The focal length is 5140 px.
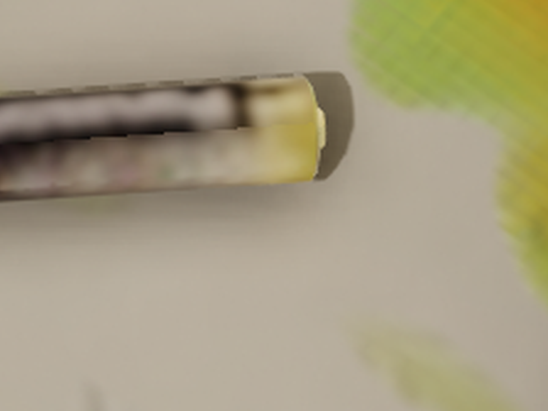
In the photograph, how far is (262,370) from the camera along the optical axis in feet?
1.601

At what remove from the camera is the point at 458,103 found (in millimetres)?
504

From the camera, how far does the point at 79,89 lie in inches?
19.68

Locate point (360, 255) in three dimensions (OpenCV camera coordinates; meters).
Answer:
(0.008, 0.005, 0.495)

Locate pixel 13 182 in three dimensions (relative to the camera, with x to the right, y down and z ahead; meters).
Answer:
(-0.025, -0.002, 0.486)

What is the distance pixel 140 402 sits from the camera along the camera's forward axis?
48.5cm

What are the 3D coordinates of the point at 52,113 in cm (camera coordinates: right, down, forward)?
(-2.1, -0.9, 48.7)

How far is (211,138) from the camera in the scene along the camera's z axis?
0.488 metres

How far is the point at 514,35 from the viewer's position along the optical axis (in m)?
0.508

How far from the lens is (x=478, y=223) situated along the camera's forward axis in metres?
0.498

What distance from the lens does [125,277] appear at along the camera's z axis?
0.491 m

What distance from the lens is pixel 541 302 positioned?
0.495 m
